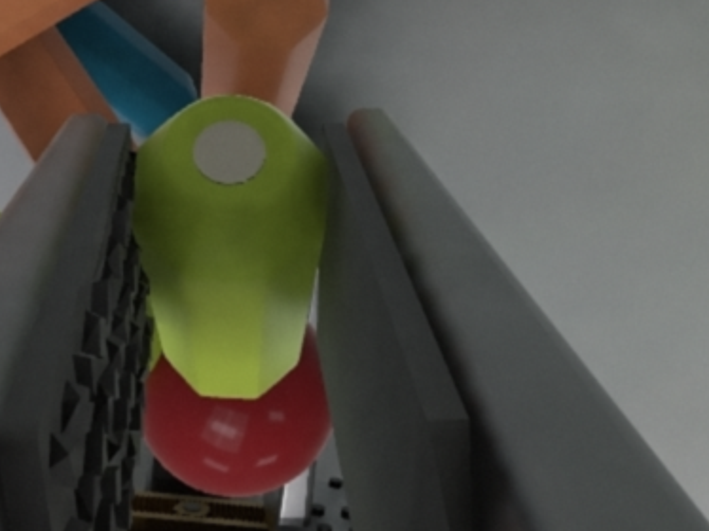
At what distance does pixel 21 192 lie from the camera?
6.4 centimetres

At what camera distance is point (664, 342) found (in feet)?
0.963

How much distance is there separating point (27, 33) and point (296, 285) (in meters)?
0.076

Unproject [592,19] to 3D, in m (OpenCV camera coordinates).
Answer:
(0.055, -0.057, 0.220)

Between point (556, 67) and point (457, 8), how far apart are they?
0.030 m

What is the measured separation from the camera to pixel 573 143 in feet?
0.795

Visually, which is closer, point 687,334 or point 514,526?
point 514,526

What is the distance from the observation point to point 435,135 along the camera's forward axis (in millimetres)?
238

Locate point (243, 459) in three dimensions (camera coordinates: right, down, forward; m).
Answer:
(-0.017, 0.029, 0.131)

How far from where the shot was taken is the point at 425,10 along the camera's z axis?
215mm

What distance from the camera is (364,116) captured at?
0.273 ft

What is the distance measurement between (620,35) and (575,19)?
0.012 meters

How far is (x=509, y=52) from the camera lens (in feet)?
0.734

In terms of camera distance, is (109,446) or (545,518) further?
(109,446)

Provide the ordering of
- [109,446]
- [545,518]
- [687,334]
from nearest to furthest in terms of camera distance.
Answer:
1. [545,518]
2. [109,446]
3. [687,334]

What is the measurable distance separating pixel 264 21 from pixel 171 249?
0.056 m

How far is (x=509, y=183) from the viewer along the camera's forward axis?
249 millimetres

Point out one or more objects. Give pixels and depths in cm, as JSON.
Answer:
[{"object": "yellow green stick", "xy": [237, 239], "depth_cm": 7.2}]
